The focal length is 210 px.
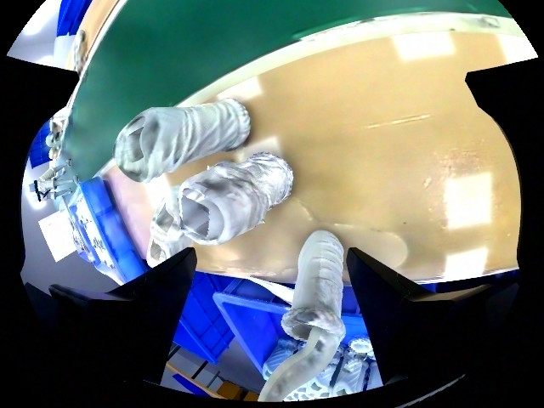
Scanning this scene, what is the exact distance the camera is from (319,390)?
367mm

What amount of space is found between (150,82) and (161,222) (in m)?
0.300

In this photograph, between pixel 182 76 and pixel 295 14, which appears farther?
pixel 182 76

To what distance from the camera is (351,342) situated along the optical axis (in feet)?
1.316

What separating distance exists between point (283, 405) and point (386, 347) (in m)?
0.054

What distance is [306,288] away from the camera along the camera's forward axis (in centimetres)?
19.2

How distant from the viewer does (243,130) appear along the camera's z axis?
0.245 metres

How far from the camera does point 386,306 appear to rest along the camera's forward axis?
71 mm

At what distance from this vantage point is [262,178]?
0.203 metres

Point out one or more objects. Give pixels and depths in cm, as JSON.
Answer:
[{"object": "hollow wrinkled sleeve", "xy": [247, 195], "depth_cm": 16.6}]

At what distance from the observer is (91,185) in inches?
17.94

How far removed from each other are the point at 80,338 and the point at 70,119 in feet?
3.877

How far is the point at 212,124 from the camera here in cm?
20.9

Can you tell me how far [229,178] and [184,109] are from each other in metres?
0.099

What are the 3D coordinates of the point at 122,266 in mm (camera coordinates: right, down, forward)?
(-462, 193, 516)

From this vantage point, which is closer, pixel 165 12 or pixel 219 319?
pixel 165 12

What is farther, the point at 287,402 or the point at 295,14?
the point at 295,14

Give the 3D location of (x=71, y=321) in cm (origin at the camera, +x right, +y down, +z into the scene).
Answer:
(-7.1, 4.2, 4.1)
